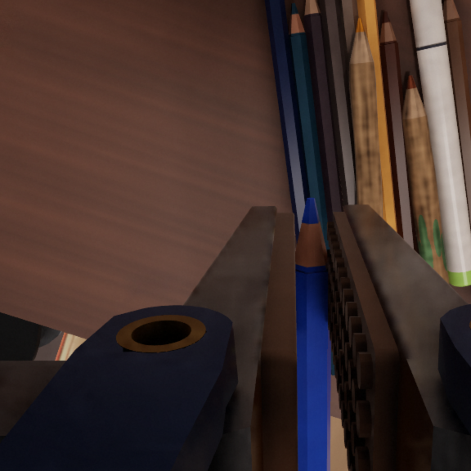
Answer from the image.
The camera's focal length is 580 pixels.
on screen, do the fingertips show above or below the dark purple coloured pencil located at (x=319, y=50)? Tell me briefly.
In the photo, the fingertips are below the dark purple coloured pencil located at (x=319, y=50).

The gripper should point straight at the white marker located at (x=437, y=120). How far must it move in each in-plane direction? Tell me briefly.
It needs 5.3 cm right and 1.6 cm up.

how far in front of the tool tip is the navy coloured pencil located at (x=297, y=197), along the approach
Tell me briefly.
Looks like 13.9 cm.

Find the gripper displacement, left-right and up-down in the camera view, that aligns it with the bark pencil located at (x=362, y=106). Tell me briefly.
Roughly 2.3 cm right and 2.1 cm up.

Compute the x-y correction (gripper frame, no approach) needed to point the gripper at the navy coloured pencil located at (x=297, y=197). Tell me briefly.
It's 0.1 cm left and 1.5 cm down.

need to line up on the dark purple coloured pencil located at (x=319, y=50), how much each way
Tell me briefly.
0.7 cm right and 4.2 cm up, roughly.

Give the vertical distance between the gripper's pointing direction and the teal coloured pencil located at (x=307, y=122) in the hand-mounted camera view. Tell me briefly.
I'd say 1.5 cm up.

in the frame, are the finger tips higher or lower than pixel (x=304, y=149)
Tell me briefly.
In the frame, the finger tips appear lower than pixel (x=304, y=149).

